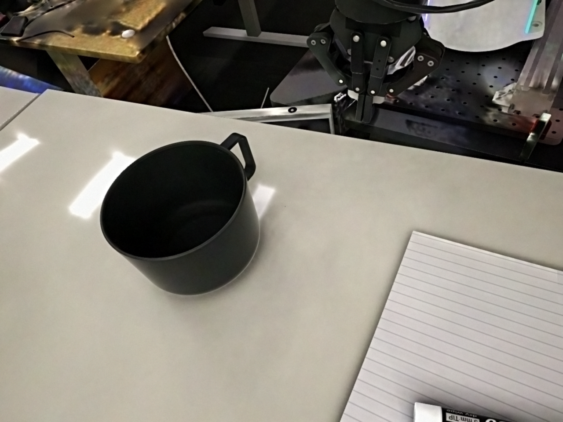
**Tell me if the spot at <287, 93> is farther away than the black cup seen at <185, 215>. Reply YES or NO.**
YES

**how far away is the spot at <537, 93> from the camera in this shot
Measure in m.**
The camera is 0.56 metres from the spot at <537, 93>.

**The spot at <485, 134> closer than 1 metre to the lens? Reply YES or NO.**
YES

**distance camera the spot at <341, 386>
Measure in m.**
0.31 metres.

